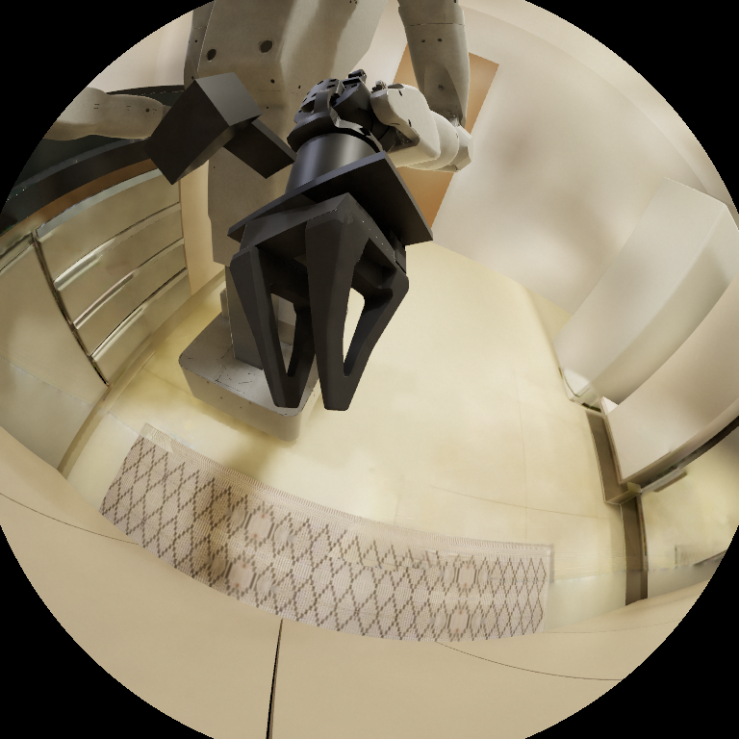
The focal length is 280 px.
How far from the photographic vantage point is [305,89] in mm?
307

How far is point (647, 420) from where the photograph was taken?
3.363ft

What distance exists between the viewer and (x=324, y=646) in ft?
1.20

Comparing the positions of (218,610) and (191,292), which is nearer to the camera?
(218,610)

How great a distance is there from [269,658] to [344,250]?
51.5 centimetres

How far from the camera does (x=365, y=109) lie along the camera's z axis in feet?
0.44

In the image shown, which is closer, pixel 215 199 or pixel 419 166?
pixel 419 166

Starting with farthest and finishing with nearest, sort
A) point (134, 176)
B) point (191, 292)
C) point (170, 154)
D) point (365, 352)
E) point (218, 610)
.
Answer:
point (191, 292) → point (134, 176) → point (218, 610) → point (365, 352) → point (170, 154)

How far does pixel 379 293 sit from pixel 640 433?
74.77 inches

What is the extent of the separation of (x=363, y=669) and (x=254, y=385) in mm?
820

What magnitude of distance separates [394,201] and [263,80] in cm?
45.0

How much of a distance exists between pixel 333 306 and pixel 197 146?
8.3cm

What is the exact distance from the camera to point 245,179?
421mm

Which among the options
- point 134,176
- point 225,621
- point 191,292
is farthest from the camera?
point 191,292

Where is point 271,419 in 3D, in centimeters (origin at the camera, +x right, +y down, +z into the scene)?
(-31.4, 16.0, 84.2)

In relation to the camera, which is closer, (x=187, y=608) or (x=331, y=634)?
(x=187, y=608)

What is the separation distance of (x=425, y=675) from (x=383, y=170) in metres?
0.66

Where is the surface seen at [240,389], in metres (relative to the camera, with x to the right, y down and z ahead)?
(-0.414, 0.063, 0.816)

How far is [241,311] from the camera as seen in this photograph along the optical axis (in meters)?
0.71

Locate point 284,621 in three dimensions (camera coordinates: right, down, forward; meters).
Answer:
(-0.218, 0.643, 0.474)

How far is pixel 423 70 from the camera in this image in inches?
11.27

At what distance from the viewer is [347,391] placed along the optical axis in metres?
0.12

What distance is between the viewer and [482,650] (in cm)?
41.4
